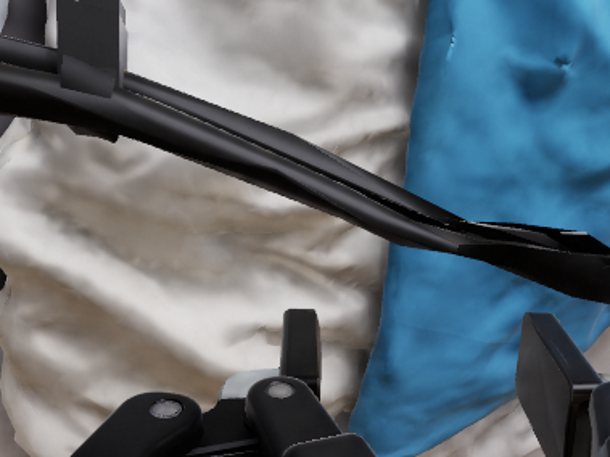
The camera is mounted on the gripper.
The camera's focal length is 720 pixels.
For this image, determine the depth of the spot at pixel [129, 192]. Around 275 mm
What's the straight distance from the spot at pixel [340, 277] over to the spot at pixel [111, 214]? Around 104 mm
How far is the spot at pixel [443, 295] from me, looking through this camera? Around 323 mm
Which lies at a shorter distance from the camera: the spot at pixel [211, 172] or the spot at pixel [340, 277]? The spot at pixel [211, 172]
